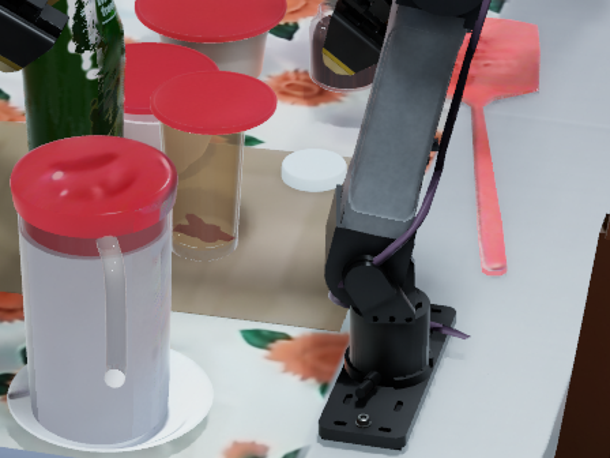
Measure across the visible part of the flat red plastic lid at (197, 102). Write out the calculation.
Actual span: about 10.4 cm
Edge pixels: (150, 102), (277, 102)
Span in pixels = 277 - 150 = 127 px
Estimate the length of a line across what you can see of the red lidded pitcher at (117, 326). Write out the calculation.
Actual span: about 10.9 cm
Edge pixels: (26, 330), (170, 325)
Span in pixels = sqrt((170 - 26)^2 + (330 - 325)^2) = 144 px
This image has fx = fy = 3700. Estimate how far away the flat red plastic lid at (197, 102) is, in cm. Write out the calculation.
Depth = focal length * actual span / span in pixels = 3700 * 10.4 / 127 = 303.0 cm
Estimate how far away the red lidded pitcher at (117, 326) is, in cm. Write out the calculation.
Depth = focal length * actual span / span in pixels = 3700 * 10.9 / 144 = 280.1 cm
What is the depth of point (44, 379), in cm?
281.8
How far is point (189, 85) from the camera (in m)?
3.038
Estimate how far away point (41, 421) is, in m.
2.847
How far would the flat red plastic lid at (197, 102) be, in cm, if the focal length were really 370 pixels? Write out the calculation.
Depth = focal length * actual span / span in pixels = 370 * 10.4 / 127 = 30.3 cm
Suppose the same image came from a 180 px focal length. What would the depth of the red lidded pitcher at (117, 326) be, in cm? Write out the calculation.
Depth = focal length * actual span / span in pixels = 180 * 10.9 / 144 = 13.6 cm
